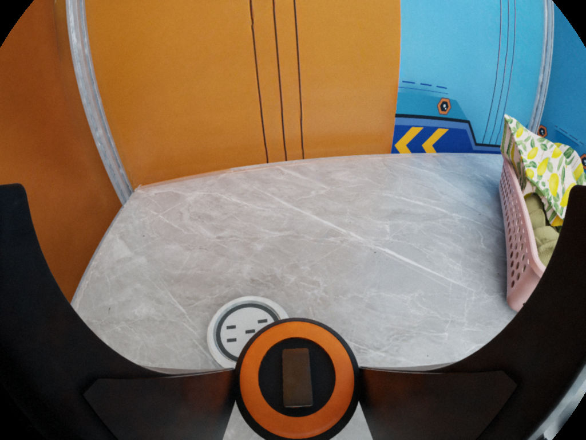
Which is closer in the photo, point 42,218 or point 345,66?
point 42,218

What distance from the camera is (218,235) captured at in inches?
11.63

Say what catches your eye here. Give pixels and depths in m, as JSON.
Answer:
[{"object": "pink plastic basket", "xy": [526, 284], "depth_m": 0.140}]

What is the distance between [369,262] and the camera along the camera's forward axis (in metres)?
0.246

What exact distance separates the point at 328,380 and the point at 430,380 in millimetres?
58

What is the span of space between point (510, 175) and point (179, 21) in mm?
586

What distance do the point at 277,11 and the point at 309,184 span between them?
0.310 meters

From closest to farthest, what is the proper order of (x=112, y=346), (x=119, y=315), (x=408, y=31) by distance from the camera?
(x=112, y=346) < (x=119, y=315) < (x=408, y=31)

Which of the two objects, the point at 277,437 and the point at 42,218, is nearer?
the point at 277,437

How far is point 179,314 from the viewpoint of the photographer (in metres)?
0.207

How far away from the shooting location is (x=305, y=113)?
41.2 centimetres

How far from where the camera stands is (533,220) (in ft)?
0.617

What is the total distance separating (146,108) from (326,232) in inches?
15.70

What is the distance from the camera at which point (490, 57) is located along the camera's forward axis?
1.071 feet

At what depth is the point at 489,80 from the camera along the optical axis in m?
0.368

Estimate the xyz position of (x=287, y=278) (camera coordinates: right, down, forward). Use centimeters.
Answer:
(-0.6, 6.0, 23.8)

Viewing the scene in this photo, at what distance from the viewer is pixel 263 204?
34.0 centimetres

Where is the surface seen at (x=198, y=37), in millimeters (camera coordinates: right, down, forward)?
(-160, -310, 291)
